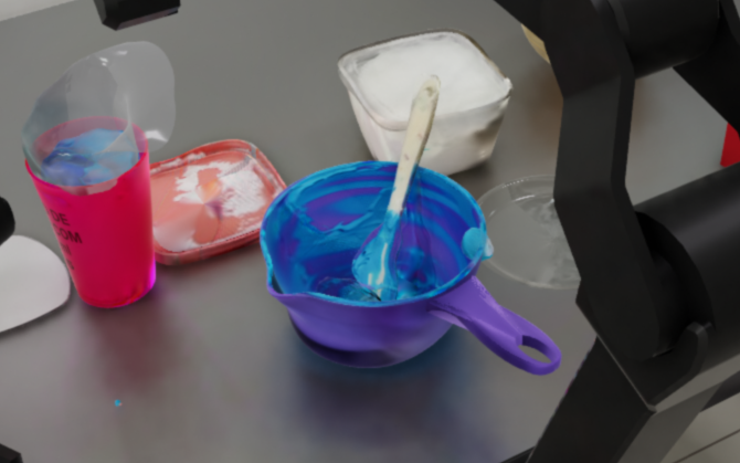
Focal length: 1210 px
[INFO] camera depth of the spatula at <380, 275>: 895mm
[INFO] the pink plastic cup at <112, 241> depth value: 888mm
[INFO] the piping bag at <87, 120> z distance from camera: 838mm
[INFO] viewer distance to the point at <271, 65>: 1203mm
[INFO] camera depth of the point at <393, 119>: 1000mm
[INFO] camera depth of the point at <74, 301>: 942mm
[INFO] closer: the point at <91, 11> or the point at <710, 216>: the point at <710, 216>
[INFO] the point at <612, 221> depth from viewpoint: 362mm
